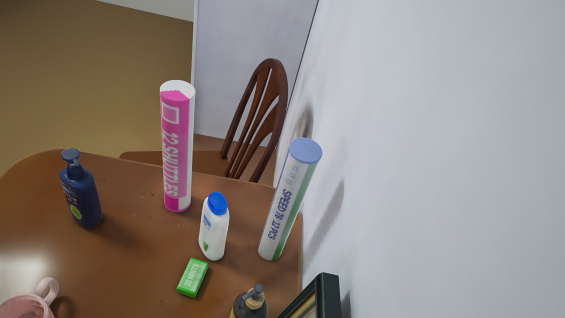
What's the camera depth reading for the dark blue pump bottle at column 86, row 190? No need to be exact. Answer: roughly 0.86 m
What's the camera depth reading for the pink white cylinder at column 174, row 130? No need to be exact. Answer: roughly 0.83 m
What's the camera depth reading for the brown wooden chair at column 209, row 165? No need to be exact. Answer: roughly 1.63 m
